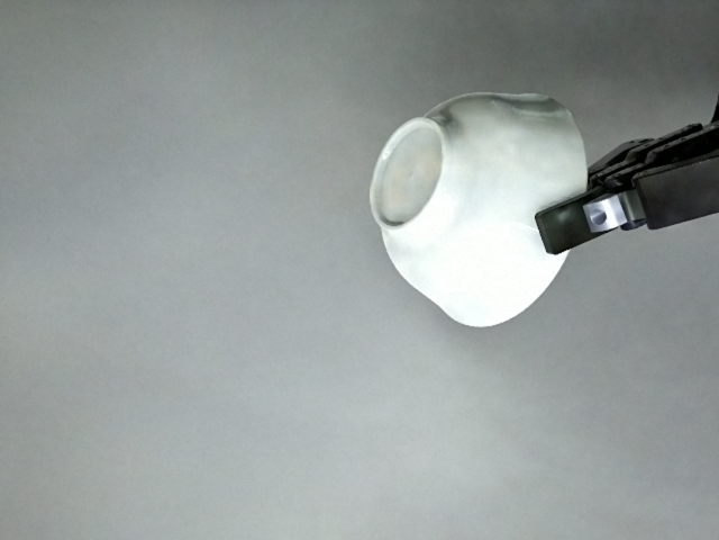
The depth of the white bowl located at (492, 151) is 84.8 cm.
From the viewpoint of this photo, the surface at (546, 177) is 84.9 cm away.
The distance between the camera and the surface at (52, 179) comes out to 100.2 cm.
Between the surface at (318, 304) and the white bowl located at (492, 151), the distance is 15.1 cm.
The surface at (229, 63) appears at a camera distance of 105.8 cm.
